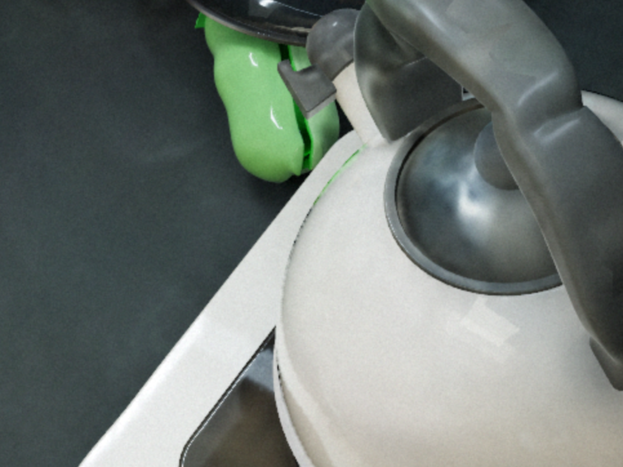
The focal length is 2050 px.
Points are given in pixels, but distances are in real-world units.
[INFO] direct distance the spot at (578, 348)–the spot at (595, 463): 1.0 inches
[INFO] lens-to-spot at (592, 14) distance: 24.5 inches
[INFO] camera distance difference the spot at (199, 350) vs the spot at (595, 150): 4.8 inches
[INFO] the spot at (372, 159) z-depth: 18.7 inches
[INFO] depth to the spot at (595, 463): 17.4 inches
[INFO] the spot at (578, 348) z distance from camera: 17.2 inches
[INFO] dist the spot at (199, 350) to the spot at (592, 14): 7.0 inches
